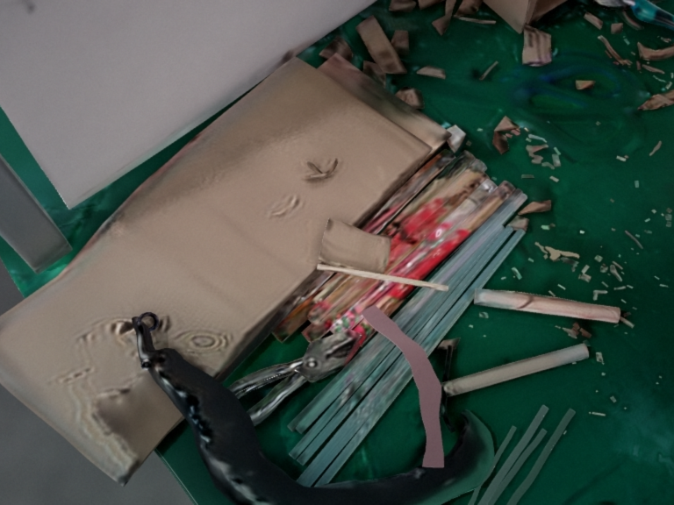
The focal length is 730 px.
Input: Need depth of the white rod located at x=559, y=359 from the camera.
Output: Approximately 61.4 centimeters
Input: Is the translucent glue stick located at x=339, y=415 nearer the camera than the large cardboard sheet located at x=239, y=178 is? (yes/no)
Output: Yes
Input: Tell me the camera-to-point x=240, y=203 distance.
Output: Approximately 69.8 centimeters
